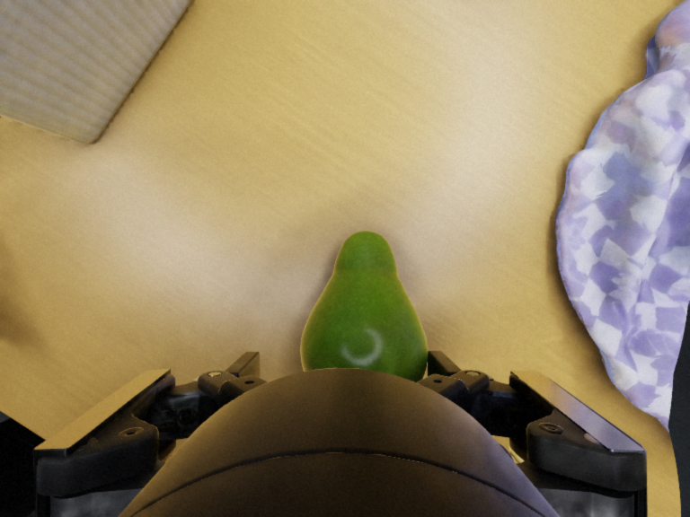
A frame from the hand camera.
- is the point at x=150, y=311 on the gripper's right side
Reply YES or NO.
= NO
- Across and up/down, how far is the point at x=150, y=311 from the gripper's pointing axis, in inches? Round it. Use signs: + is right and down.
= (-5, -1)
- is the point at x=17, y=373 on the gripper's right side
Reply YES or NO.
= NO
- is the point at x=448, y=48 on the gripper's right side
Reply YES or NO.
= YES
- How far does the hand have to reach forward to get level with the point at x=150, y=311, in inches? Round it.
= 1
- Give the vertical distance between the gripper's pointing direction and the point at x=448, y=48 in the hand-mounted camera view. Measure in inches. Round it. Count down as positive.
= -7
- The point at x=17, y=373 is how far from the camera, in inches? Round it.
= 9
